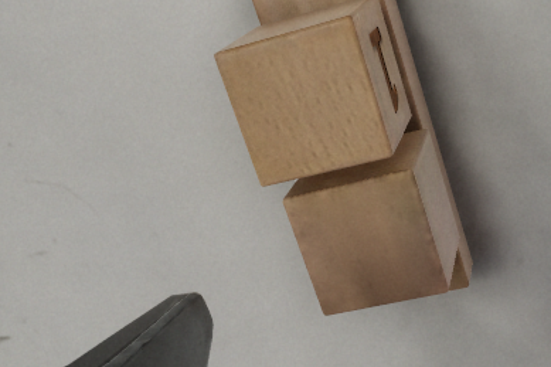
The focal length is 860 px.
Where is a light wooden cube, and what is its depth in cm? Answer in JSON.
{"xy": [315, 91], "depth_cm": 17.5}
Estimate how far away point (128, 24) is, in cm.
22.4
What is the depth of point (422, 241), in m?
0.185
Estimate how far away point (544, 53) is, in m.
0.210
